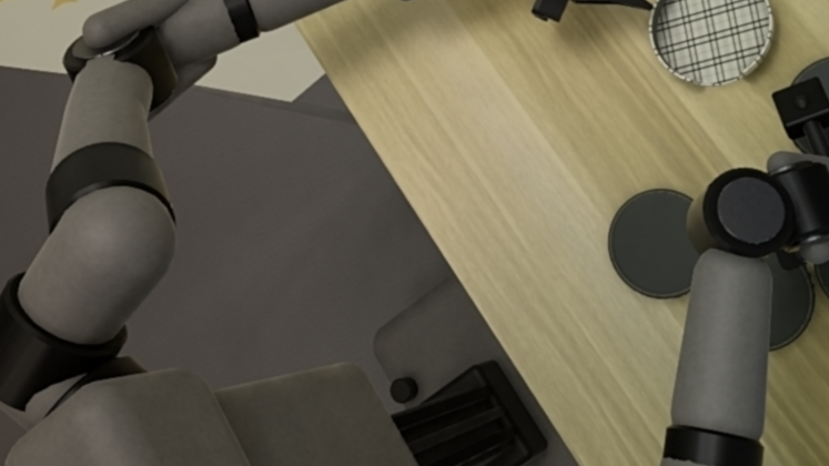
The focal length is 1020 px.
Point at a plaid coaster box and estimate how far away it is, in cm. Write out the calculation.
Pixel: (714, 10)
Edges: (657, 55), (768, 2)
Apparent span = √((768 - 657)² + (55 - 2)²) = 123 px
Real span ≈ 11.6 cm
Distance = focal length · real span / apparent span = 1020 · 11.6 / 123 = 96.2 cm
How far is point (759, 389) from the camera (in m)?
0.677
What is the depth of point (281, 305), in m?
2.027
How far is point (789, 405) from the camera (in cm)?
93.5
